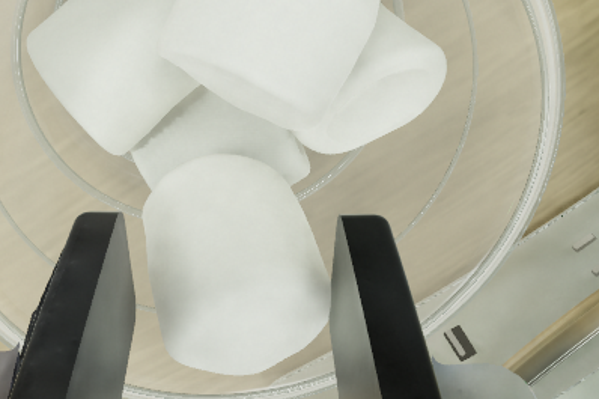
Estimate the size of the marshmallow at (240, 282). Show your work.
Actual size ≈ 3.8 cm
Edge pixels: (211, 153), (260, 371)
Apparent size = sqrt((260 - 211)^2 + (371 - 153)^2) = 223 px
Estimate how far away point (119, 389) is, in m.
0.079
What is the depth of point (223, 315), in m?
0.087
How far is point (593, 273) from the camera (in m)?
0.148
